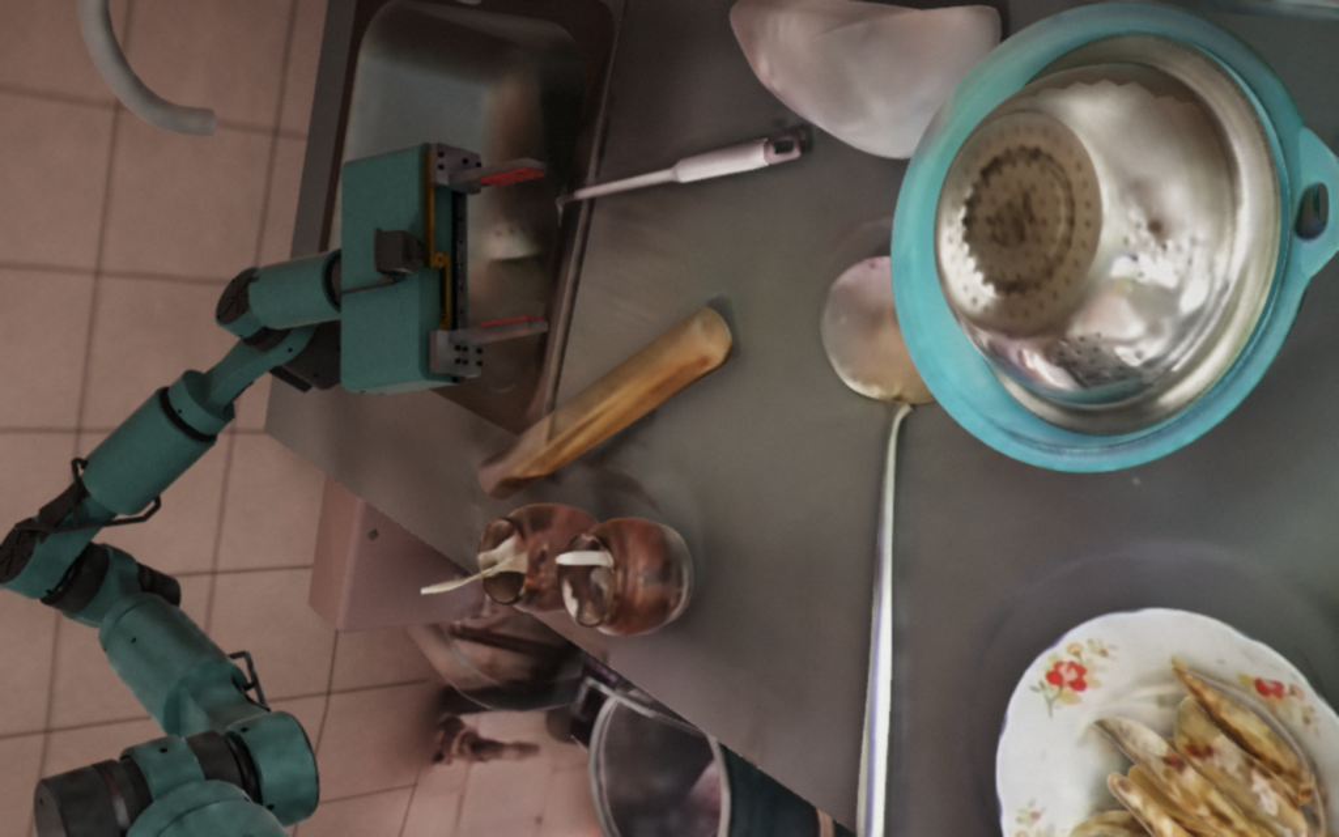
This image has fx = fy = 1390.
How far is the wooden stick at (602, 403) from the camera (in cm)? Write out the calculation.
Actual span ≈ 4.2 cm
Opposite edges: (589, 384), (621, 429)
Span in pixels = sqrt((621 - 589)^2 + (429 - 384)^2) = 55 px
Distance = focal length * actual span / span in pixels = 1390 * 4.2 / 55 = 106.1 cm
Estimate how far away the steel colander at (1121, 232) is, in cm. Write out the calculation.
Actual span ≈ 16.0 cm
Opposite edges: (978, 351), (1260, 118)
Span in pixels = sqrt((1260 - 978)^2 + (351 - 118)^2) = 366 px
Distance = focal length * actual span / span in pixels = 1390 * 16.0 / 366 = 60.8 cm
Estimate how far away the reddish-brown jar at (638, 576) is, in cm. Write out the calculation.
Actual span ≈ 9.6 cm
Opposite edges: (558, 576), (692, 576)
Span in pixels = 692 - 558 = 134 px
Distance = focal length * actual span / span in pixels = 1390 * 9.6 / 134 = 99.6 cm
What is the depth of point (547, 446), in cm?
106.9
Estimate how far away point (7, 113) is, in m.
1.24
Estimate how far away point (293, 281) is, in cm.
93.9
